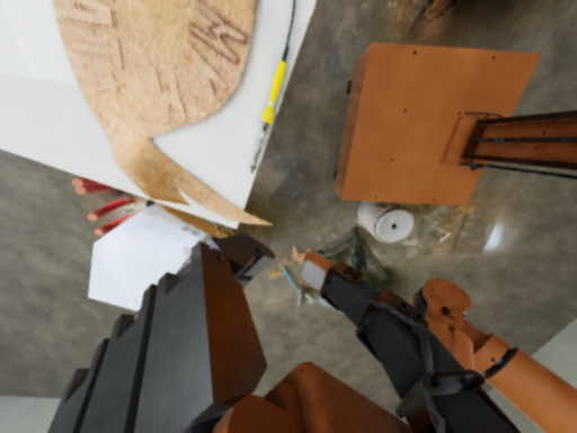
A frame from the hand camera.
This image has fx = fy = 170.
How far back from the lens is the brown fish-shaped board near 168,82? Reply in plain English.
It's 33.9 cm away.
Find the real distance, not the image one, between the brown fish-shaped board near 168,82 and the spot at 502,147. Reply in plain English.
My estimate is 102.7 cm.
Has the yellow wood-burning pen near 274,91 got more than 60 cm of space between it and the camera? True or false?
False.
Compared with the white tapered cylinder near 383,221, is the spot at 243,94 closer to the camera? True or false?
True.
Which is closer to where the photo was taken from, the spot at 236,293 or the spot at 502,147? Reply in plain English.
That would be the spot at 236,293.
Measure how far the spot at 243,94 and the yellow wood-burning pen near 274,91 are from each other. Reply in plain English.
Close to 6.6 cm.
